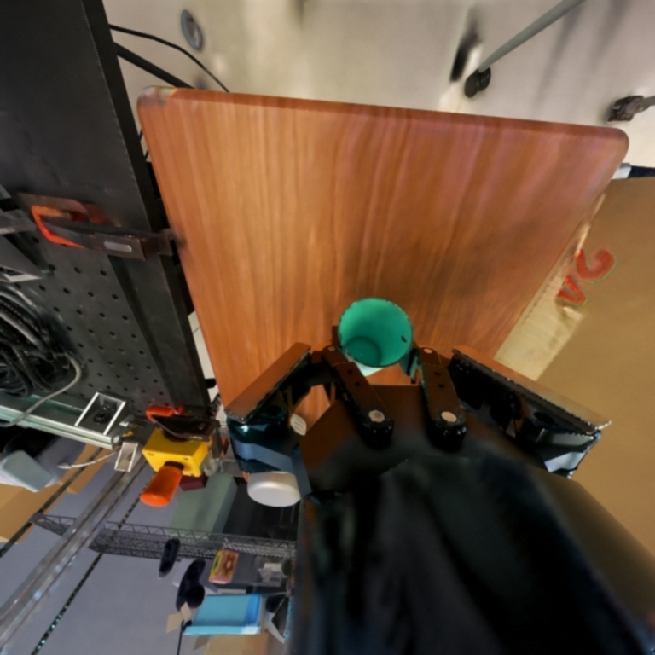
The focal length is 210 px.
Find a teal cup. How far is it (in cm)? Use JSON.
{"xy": [362, 324], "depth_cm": 17.9}
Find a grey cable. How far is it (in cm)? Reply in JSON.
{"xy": [24, 415], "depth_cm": 26.8}
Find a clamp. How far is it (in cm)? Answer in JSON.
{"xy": [49, 217], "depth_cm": 17.0}
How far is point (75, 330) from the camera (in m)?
0.246
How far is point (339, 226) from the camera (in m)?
0.176
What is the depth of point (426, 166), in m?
0.152
